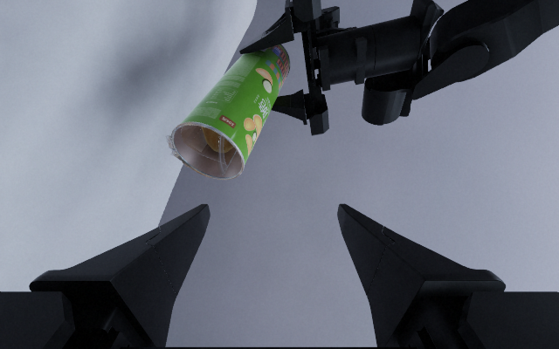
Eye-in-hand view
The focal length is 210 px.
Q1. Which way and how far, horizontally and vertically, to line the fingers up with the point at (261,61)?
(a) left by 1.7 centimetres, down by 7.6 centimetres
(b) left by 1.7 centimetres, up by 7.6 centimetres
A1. (b)

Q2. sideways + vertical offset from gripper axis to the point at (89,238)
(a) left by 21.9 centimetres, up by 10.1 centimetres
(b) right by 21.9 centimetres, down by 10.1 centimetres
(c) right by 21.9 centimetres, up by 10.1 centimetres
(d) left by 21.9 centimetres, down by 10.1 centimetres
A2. (d)

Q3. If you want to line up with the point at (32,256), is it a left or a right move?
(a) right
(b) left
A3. (b)

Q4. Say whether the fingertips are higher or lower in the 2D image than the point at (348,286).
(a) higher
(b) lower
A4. (a)

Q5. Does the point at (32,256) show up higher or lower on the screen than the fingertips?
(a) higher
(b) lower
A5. (b)

